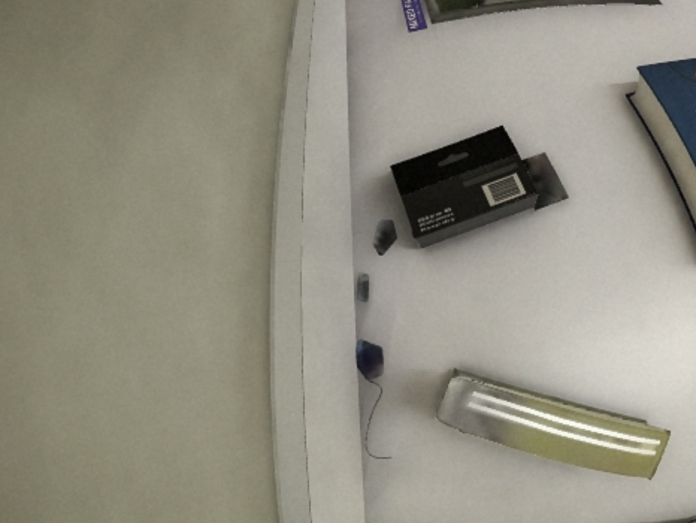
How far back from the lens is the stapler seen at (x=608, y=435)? The stapler seen at (x=608, y=435) appears at a camera distance of 17.3 cm.
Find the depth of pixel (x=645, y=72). The distance between the lens and pixel (x=645, y=72) is 21.7 cm.
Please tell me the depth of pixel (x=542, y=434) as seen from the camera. Looking through the camera, pixel (x=542, y=434) is about 19.0 cm away.
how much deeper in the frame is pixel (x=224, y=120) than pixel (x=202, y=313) How much farther pixel (x=224, y=120) is than pixel (x=202, y=313) from the camera: 3.1 cm.
